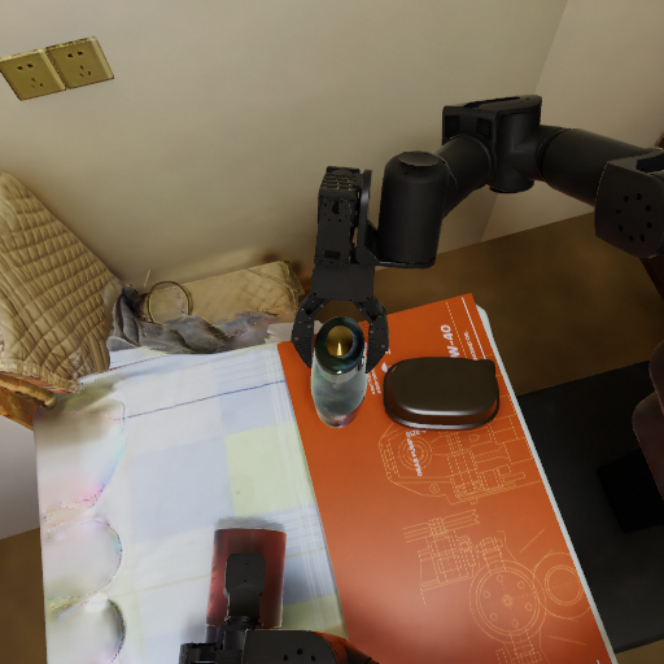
### From this vantage point, how far off is the green clear container seen at (341,366)? (Unit: metres)
0.82

### Out of the dark oval container seen at (451,394) and the point at (555,199), which is closer in?
dark oval container seen at (451,394)

### closer one? the point at (610,442) / the point at (7,471)
point at (7,471)

